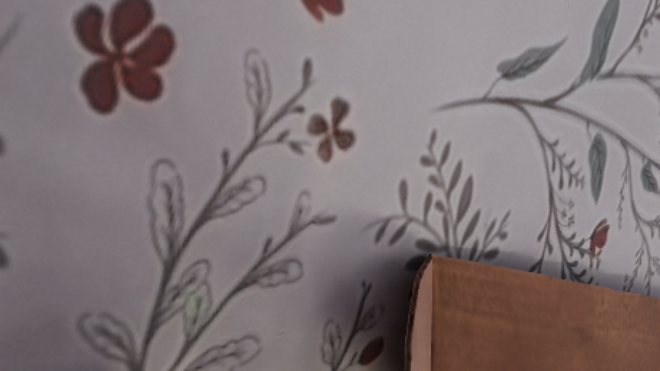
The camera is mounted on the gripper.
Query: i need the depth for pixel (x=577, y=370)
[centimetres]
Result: 19.2
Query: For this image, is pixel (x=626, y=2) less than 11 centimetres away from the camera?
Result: No
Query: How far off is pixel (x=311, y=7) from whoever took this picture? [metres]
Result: 0.109
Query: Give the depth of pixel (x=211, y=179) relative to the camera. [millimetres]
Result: 103
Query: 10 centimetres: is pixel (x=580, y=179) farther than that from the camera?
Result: Yes
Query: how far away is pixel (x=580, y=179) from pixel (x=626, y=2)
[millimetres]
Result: 52
